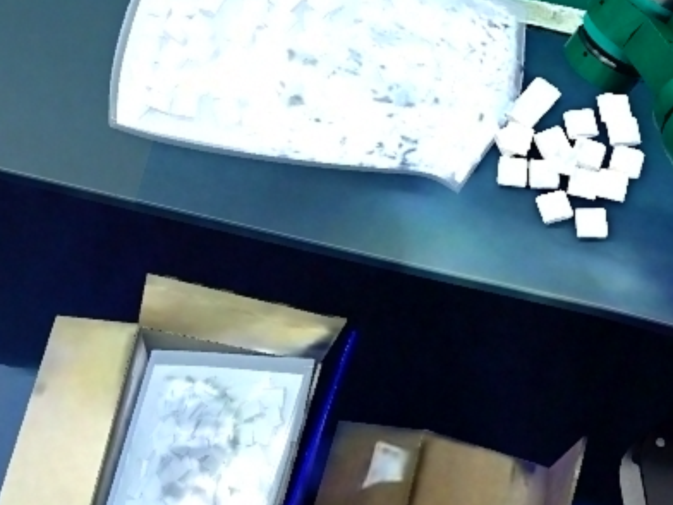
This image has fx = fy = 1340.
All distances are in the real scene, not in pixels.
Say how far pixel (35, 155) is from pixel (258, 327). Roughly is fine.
0.4 metres
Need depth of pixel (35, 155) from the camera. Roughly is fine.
1.6 metres
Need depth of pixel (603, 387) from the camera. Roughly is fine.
2.3 metres
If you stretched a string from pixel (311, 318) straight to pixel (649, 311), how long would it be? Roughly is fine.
0.4 metres
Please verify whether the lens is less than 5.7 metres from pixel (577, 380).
yes
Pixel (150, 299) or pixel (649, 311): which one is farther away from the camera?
pixel (150, 299)
